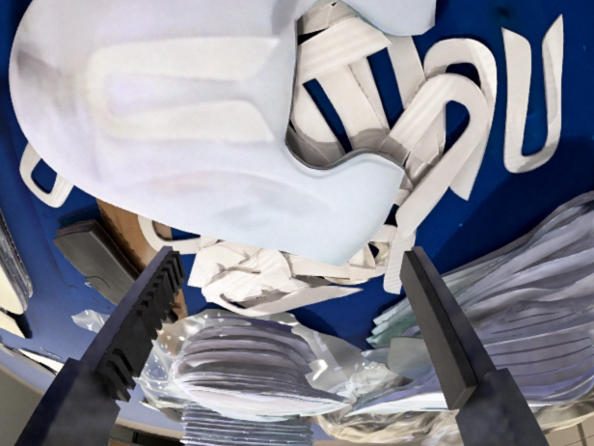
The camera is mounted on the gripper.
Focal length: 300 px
What's the camera's distance to pixel [34, 252]? (in centimetres)

31.1 centimeters

Pixel [588, 85] or pixel [579, 271], which one's closer?

pixel [588, 85]

I need to know: is pixel [370, 333] nearer the camera than pixel [476, 155] is? Answer yes or no.

no

how far away is pixel [370, 333] from pixel [579, 271]
(in centimetres)

28.5 centimeters

distance camera pixel [186, 77]
(in centimetres)

15.7 centimeters

Work out how far pixel [357, 37] is from the camera's viewpoint. (in centimetres)

15.2 centimeters

